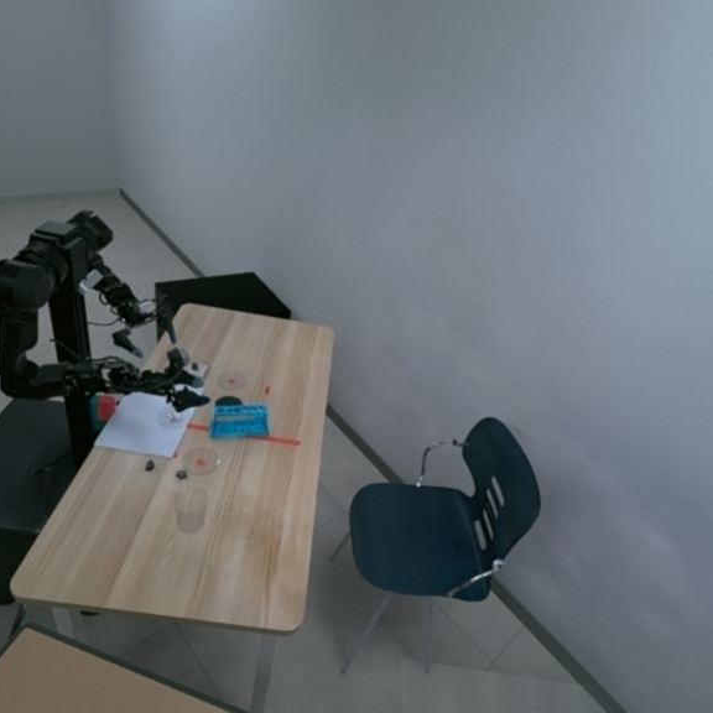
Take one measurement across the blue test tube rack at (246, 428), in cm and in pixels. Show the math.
True size ~ 15.7 cm
Edges: (210, 422), (265, 419)
Size in pixels = sqrt((265 - 210)**2 + (422 - 419)**2) = 55 px
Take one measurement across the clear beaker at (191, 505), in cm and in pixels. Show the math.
True size ~ 11.3 cm
Edges: (191, 485), (191, 534)
Size in pixels = 534 - 485 = 49 px
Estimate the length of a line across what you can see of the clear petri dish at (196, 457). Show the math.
True size ~ 9.9 cm
Edges: (181, 461), (220, 461)
Size in pixels = 220 - 181 = 39 px
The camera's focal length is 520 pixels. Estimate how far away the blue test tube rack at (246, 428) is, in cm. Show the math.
Distance = focal length * true size / size in pixels = 520 * 15.7 / 55 = 148.4 cm
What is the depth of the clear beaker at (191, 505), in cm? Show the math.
Distance = focal length * true size / size in pixels = 520 * 11.3 / 49 = 119.9 cm
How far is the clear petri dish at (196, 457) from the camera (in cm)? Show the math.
Distance = focal length * true size / size in pixels = 520 * 9.9 / 39 = 132.0 cm
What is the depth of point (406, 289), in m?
2.058
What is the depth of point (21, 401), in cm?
174.7
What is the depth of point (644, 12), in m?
1.211
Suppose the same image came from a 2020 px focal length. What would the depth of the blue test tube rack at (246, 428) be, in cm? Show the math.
Distance = focal length * true size / size in pixels = 2020 * 15.7 / 55 = 576.6 cm
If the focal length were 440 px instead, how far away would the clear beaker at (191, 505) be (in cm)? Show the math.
Distance = focal length * true size / size in pixels = 440 * 11.3 / 49 = 101.5 cm
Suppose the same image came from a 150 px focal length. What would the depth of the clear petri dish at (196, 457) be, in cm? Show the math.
Distance = focal length * true size / size in pixels = 150 * 9.9 / 39 = 38.1 cm
